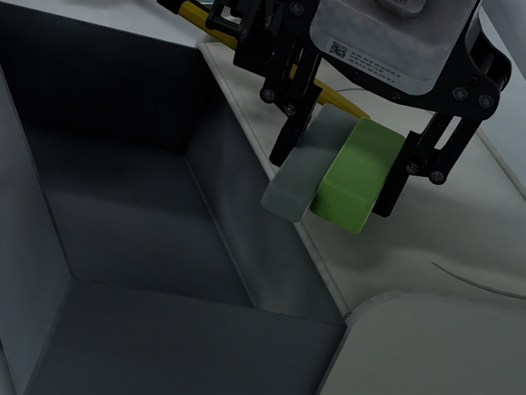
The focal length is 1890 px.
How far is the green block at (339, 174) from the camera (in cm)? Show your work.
True size ≈ 4.1 cm
Edge pixels: (291, 151), (379, 193)
Size in the image = √((379 - 291)² + (193 - 151)²) = 98 px
Depth = focal length × true size / size in the image = 1890 × 4.1 / 98 = 79.1 cm
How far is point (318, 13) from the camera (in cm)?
56.9
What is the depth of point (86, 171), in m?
0.879
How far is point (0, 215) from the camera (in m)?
0.761
